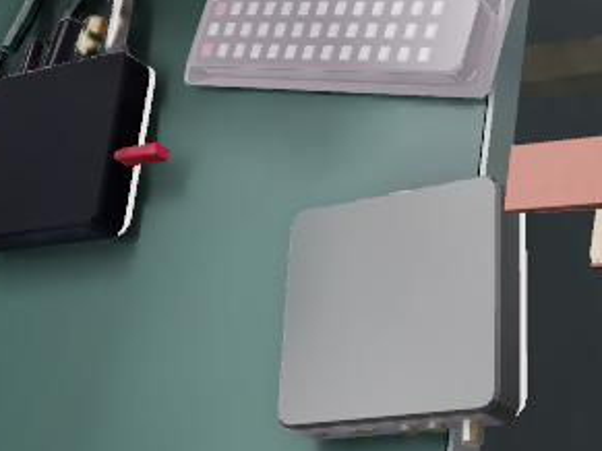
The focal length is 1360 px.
Tell me which of point (x=458, y=329) and the black set-top box seen at (x=94, y=112) sits nearer to the lens.
Point (x=458, y=329)
I need the actual distance from the black set-top box seen at (x=94, y=112) to point (x=127, y=116), not the on-screen one.
0.019 m
Range to point (x=32, y=83)?
0.773 m
Work out how far point (x=139, y=135) is from point (x=392, y=238).
0.200 m
Let me know the depth of point (x=392, y=238).
0.593 m
How far from the camera would you say point (x=48, y=158) is?
0.742 m
Guess how far point (x=127, y=116) is from the lens.
0.730 m
